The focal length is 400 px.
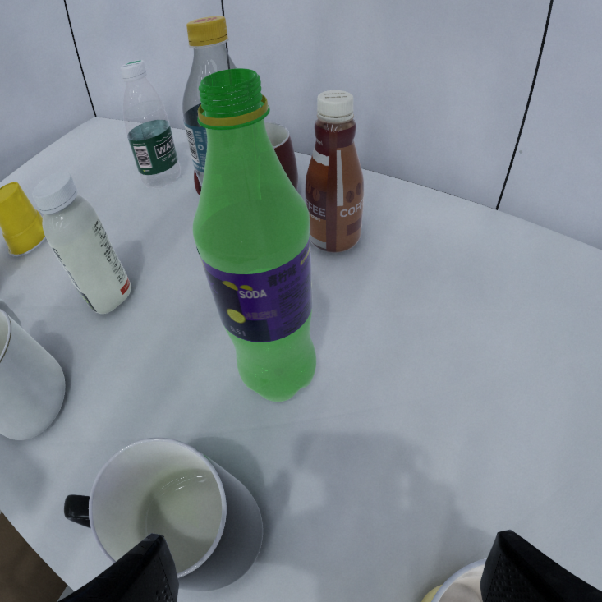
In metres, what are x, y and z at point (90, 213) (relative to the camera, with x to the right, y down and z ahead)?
(-0.187, -0.075, 0.320)

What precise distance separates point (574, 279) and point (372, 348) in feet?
0.845

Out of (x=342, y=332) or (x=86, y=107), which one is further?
(x=86, y=107)

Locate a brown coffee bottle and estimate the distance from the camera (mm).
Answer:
(342,229), 394 mm

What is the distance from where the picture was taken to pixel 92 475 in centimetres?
28.1

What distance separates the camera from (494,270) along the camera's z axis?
399 mm

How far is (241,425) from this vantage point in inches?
12.15

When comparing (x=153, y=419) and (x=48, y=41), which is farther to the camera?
(x=48, y=41)

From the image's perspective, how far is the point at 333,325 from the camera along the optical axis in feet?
1.201

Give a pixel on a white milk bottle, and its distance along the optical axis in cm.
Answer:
(97, 259), 34.1 cm

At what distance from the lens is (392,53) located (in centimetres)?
39.1

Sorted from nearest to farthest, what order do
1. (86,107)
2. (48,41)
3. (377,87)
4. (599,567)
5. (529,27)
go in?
(599,567), (529,27), (377,87), (48,41), (86,107)

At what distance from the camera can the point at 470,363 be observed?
0.331m

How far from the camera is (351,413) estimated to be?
310mm

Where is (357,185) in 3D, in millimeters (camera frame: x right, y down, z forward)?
(52, -108, 365)

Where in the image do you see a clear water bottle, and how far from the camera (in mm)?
[148,107], 434 mm

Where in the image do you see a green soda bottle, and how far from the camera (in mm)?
(240, 185), 171 mm

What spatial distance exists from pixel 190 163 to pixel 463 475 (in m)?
0.533

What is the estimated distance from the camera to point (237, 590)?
227 mm

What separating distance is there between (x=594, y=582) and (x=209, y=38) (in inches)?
19.77

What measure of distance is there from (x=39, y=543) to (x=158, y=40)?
0.674 meters
